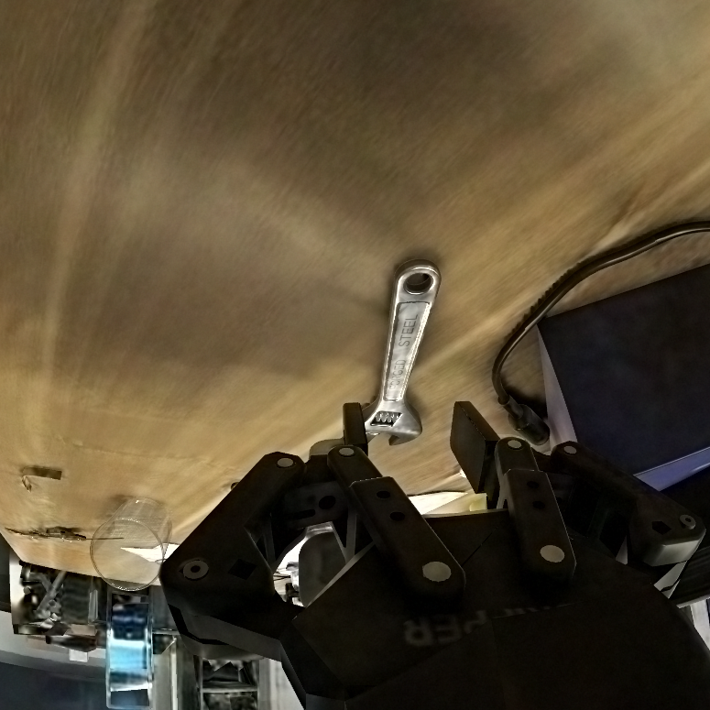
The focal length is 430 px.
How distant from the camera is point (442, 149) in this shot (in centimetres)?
11.7

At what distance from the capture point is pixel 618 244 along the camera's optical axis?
5.92 inches

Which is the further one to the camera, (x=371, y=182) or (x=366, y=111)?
(x=371, y=182)

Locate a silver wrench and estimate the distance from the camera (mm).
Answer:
(380,420), 243 mm

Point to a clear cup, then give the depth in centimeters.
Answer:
(147,518), 35.7 centimeters

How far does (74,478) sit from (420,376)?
1.053ft

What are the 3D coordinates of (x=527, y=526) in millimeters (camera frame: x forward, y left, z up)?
(85, -39, -37)

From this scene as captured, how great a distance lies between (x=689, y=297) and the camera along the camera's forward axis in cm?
15.6

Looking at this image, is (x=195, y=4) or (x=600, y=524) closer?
(x=195, y=4)

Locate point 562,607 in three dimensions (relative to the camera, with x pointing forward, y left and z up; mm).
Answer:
(44, -27, -32)

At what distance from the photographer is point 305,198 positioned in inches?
5.04

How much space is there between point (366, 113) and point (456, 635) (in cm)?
12.5

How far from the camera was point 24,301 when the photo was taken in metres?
0.144

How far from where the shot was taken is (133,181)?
0.113 m

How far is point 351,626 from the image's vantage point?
67 millimetres

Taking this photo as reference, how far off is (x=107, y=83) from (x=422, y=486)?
37.9 centimetres

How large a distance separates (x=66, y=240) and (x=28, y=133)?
0.044 metres

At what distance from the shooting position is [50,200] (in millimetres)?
110

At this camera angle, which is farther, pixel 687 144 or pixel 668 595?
pixel 687 144
